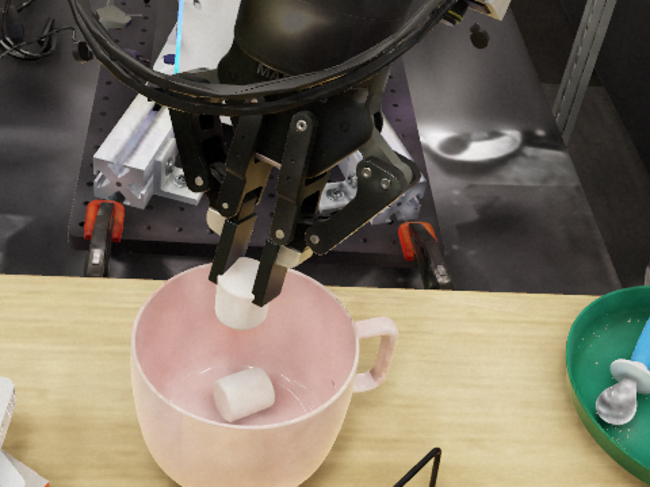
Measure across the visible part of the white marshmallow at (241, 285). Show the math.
Physical size: about 3.8 cm
Edge pixels: (241, 257), (241, 329)
Size in pixels = 329 - 257 = 72 px
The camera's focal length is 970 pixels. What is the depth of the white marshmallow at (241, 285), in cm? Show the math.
Depth = focal length * physical size / size in pixels = 970 * 3.8 / 72 = 51.2 cm
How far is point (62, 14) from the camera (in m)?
1.023
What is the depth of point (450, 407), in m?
0.632
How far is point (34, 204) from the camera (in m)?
0.800
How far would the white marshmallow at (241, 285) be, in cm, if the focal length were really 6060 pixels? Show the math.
Depth = focal length * physical size / size in pixels = 6060 * 3.8 / 72 = 319.8 cm
